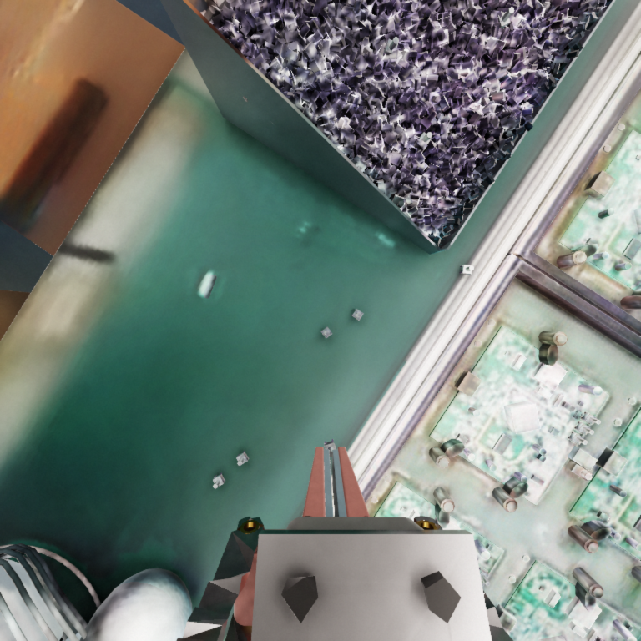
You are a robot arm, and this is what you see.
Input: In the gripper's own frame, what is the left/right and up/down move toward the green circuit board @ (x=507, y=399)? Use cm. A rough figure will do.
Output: Right by 13 cm, up by 2 cm
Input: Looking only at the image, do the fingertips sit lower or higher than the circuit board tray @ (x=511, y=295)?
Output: Lower
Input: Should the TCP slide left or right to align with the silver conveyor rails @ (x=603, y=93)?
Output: Right
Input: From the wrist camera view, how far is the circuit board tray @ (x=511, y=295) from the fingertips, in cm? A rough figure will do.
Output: 18 cm
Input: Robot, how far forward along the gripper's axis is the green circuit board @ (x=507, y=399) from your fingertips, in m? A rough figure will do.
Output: 0.06 m
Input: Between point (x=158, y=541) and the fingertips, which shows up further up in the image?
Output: The fingertips
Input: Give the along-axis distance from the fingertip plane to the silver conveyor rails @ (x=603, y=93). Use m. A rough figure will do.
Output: 0.05 m
